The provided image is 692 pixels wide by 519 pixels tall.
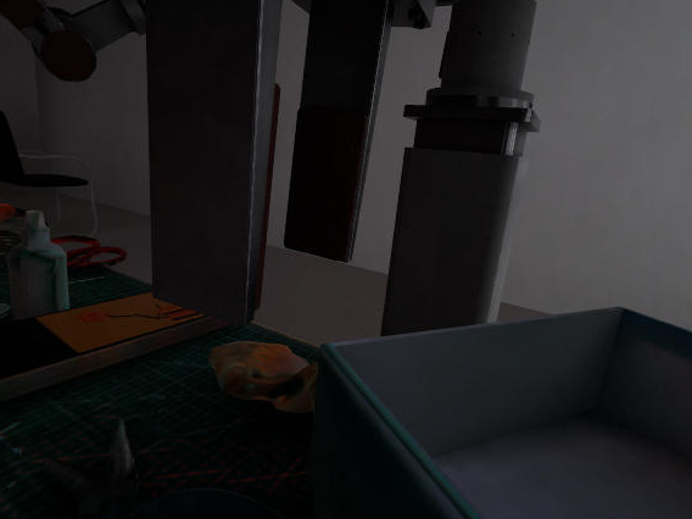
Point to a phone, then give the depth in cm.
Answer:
[16, 366], 20.6 cm

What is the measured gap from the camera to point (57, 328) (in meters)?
0.25

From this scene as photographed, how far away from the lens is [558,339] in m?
0.21

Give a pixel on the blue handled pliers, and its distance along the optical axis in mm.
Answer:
[110, 497], 144 mm

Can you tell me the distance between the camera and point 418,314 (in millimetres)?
579

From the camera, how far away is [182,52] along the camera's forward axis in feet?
0.22

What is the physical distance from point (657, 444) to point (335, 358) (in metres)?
0.19

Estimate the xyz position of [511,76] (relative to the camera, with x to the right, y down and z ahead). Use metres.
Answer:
(0.196, -0.221, 0.514)

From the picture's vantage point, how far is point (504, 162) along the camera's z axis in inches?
19.53

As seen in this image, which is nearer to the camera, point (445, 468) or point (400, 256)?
point (445, 468)

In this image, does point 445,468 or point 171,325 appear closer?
point 445,468

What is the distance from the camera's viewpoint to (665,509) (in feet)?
0.58

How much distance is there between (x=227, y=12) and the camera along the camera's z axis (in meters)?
0.06

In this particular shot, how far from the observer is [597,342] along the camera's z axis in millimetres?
230

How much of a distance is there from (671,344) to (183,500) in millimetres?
232

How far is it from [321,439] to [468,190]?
1.409ft

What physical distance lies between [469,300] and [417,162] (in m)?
0.19

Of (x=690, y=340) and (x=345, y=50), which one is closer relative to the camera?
(x=345, y=50)

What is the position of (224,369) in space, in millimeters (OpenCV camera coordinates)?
(-59, 53, 197)
